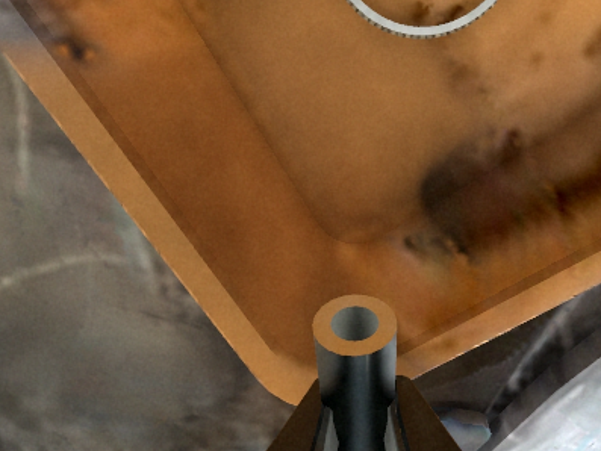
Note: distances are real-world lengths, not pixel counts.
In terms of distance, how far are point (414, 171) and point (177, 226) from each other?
7.4 cm

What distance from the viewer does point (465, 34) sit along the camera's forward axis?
0.424ft

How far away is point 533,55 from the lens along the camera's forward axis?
0.128m

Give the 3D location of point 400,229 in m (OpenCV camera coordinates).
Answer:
(0.033, 0.001, 0.148)

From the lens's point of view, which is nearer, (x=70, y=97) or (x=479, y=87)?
(x=70, y=97)

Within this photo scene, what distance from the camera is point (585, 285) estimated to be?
0.106 meters

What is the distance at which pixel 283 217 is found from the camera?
0.143m

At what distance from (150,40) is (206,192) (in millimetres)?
41

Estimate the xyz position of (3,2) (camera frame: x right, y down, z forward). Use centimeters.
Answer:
(-5.9, -4.5, 10.5)

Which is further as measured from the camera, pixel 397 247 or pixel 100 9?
pixel 397 247

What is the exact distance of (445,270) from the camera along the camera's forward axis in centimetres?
12.7

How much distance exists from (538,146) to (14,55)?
135 millimetres

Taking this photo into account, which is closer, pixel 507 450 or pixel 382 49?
pixel 382 49

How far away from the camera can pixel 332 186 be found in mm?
151

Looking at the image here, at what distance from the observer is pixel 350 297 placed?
8.0cm

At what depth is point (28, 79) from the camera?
0.361 ft

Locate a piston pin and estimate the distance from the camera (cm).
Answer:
(353,362), 7.0 cm

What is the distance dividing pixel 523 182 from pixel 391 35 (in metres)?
0.058
